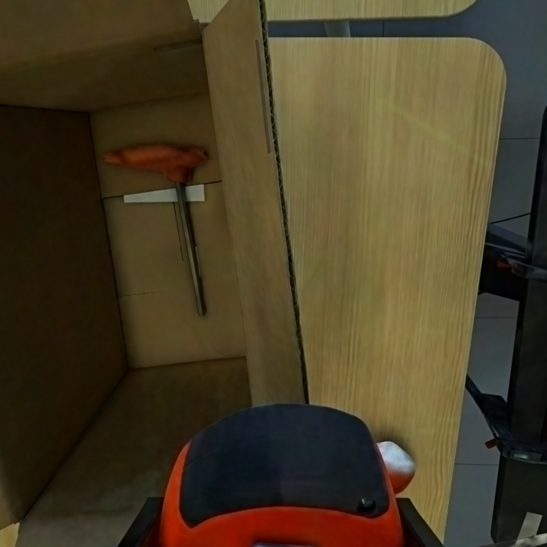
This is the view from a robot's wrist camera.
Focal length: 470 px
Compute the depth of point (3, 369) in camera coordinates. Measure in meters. 0.372 m
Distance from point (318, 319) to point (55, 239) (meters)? 0.318 m
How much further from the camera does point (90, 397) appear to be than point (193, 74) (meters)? 0.119 m
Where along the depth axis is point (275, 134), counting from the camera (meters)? 0.198 m
